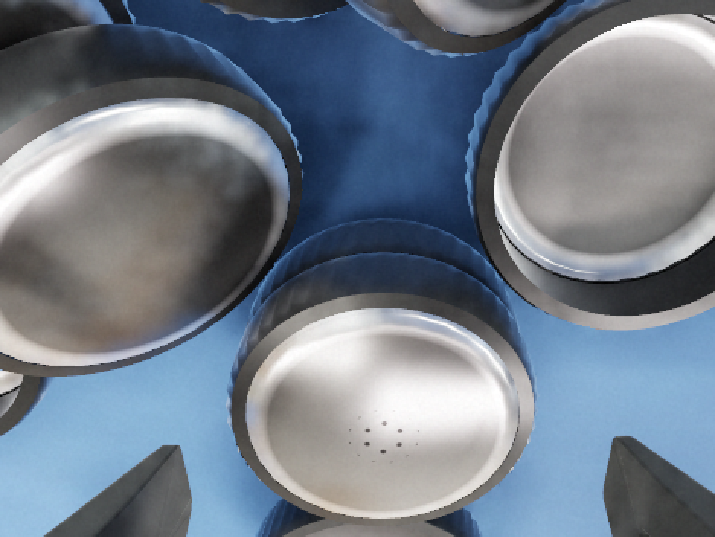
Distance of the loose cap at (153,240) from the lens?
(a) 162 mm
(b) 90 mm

(b)

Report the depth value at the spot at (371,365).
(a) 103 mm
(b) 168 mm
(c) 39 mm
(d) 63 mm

(a)

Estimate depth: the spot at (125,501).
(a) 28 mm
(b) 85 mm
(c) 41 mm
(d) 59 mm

(b)

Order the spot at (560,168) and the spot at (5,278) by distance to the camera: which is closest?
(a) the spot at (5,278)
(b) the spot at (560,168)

(a)

